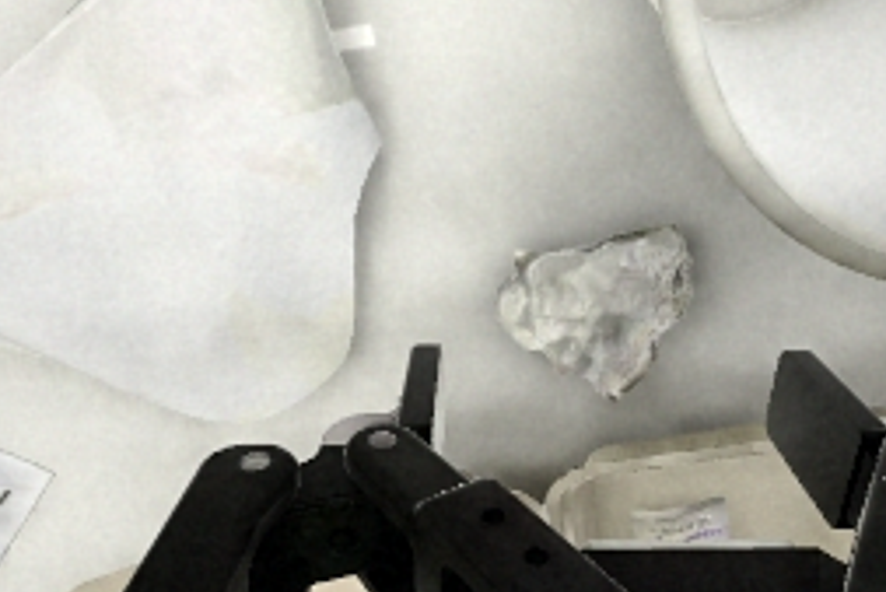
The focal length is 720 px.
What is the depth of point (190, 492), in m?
0.10
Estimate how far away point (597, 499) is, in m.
0.26
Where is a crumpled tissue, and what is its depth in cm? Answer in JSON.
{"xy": [604, 338], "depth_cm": 20.2}
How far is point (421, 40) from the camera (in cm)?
17.6
